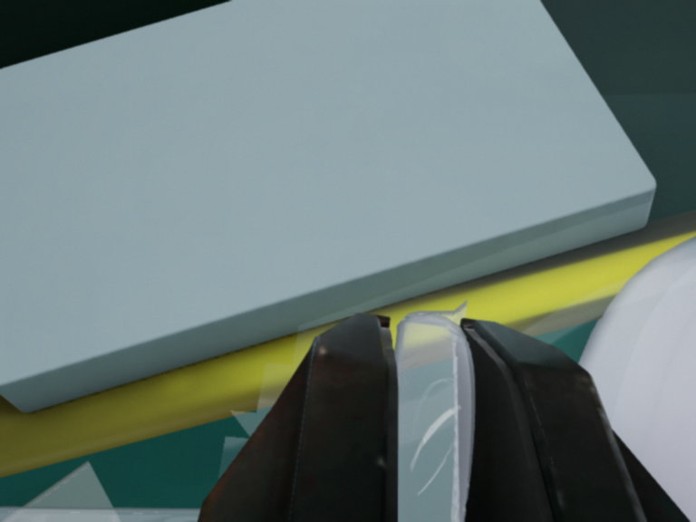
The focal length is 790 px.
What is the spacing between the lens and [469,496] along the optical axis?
0.289 feet

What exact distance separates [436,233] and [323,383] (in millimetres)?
159

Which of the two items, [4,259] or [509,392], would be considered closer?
[509,392]

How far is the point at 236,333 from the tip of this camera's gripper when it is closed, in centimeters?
13.2

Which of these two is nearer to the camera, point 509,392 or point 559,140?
point 509,392

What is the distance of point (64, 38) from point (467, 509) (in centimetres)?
31.0

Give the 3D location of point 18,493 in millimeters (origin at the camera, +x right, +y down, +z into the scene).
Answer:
(-95, 67, 227)

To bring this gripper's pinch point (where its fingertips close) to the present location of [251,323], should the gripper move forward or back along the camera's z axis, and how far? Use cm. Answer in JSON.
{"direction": "forward", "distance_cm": 12.1}

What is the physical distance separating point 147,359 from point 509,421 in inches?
6.90

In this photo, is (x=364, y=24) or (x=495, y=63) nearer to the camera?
(x=495, y=63)

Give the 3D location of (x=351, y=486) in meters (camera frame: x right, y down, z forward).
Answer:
(0.000, 0.018, 0.062)

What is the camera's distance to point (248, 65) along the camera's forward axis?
0.924 ft

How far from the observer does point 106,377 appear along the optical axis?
0.234 metres

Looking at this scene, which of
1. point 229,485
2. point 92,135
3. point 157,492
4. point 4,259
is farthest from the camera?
point 92,135

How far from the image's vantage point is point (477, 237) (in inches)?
8.87

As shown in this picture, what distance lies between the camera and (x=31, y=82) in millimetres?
295

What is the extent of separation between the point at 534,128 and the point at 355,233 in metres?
0.066

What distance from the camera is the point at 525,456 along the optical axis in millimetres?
66

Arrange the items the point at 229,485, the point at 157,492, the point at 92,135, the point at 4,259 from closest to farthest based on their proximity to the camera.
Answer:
the point at 229,485 < the point at 157,492 < the point at 4,259 < the point at 92,135

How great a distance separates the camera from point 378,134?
253 mm

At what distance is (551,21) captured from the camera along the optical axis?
0.886 ft

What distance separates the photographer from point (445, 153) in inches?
9.63

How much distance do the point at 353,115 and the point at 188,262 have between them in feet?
0.240

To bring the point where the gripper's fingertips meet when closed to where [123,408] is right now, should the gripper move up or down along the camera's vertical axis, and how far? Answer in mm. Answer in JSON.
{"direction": "down", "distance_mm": 34}

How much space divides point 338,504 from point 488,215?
0.580 feet

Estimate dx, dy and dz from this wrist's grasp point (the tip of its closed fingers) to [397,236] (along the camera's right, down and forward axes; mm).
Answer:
(3, -17, 121)

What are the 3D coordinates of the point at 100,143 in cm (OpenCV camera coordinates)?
(-8.5, -4.0, 27.1)
